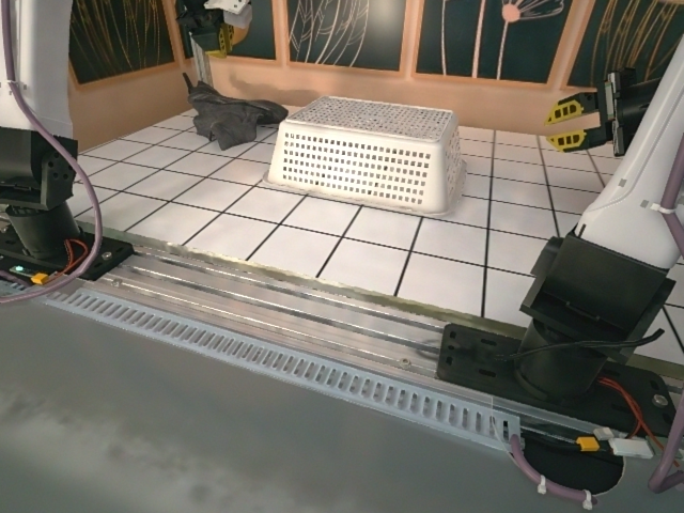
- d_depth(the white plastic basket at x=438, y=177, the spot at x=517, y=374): 24.2 cm
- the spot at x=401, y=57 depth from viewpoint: 96.9 cm
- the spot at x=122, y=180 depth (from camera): 69.1 cm
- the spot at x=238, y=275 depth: 48.2 cm
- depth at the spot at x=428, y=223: 59.0 cm
